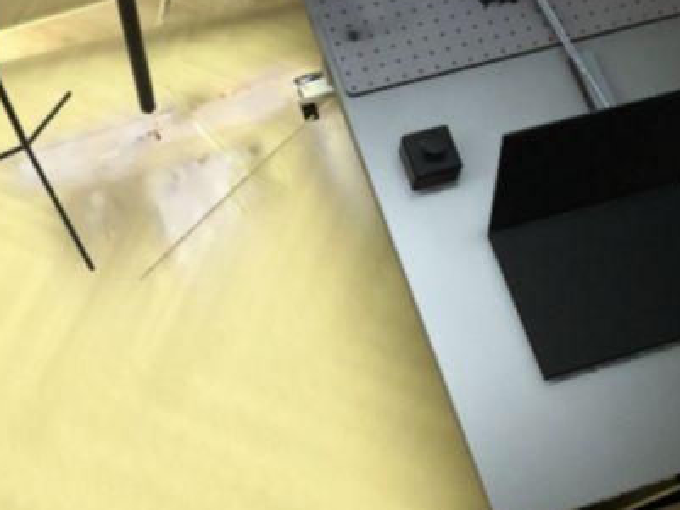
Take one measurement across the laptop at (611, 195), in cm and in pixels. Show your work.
Real size ≈ 38.1 cm
Opposite edges: (590, 111), (651, 348)
Size in the image = √((651 − 590)² + (348 − 111)²) = 245 px
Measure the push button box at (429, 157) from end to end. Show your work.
Real size ≈ 9.4 cm
Opposite edges: (422, 130), (438, 186)
Size in the image = √((438 − 422)² + (186 − 130)²) = 58 px
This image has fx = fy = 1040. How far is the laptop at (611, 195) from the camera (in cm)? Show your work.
Depth = focal length × real size / size in the image = 1040 × 38.1 / 245 = 161.7 cm
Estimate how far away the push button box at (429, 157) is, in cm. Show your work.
Depth = focal length × real size / size in the image = 1040 × 9.4 / 58 = 168.6 cm
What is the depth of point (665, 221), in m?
1.66
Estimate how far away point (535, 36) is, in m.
1.80
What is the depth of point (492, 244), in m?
1.64
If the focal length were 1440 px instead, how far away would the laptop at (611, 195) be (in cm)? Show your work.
Depth = focal length × real size / size in the image = 1440 × 38.1 / 245 = 223.9 cm
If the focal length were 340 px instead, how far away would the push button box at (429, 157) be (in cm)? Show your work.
Depth = focal length × real size / size in the image = 340 × 9.4 / 58 = 55.1 cm
